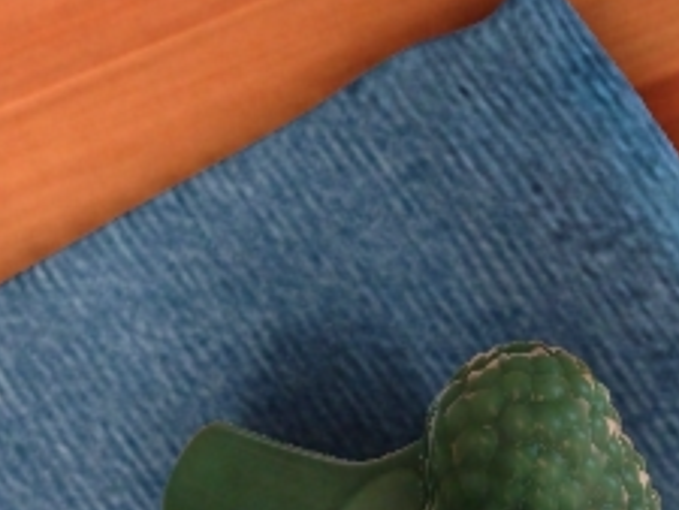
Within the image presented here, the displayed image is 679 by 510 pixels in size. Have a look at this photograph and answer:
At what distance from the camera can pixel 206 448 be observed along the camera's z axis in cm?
10.3

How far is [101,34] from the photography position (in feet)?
0.42

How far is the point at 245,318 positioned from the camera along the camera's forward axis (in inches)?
4.89

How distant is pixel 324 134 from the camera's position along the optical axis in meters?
0.12

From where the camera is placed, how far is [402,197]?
0.395 ft

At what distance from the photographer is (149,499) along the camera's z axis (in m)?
0.13

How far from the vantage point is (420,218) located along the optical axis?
120 mm
